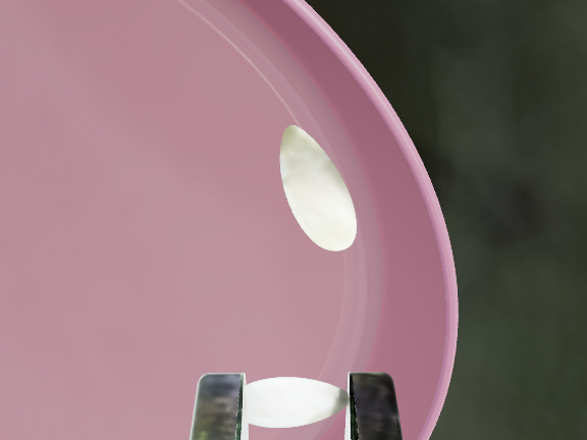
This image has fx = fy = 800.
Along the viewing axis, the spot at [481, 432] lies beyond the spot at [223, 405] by 7.2 centimeters.
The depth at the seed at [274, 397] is 12.4 centimeters.
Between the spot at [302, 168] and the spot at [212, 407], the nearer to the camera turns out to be the spot at [212, 407].
